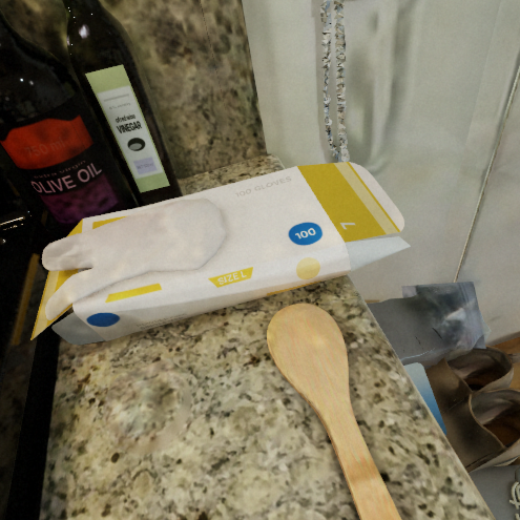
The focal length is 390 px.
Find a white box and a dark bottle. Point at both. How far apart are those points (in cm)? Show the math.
White box: at (257, 213), depth ≈ 36.8 cm
Dark bottle: at (116, 97), depth ≈ 36.9 cm
Gap in the image plane ≈ 17.6 cm
Depth gap = 36.9 - 36.8 = 0.1 cm
Total distance = √(gap in the image plane² + depth gap²) = √(17.6² + 0.1²) = 17.6 cm
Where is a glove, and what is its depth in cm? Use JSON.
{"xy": [146, 230], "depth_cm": 34.1}
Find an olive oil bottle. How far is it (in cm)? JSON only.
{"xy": [48, 102], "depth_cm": 32.8}
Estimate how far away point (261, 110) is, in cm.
50.6
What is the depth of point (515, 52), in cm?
52.7
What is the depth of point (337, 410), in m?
0.27
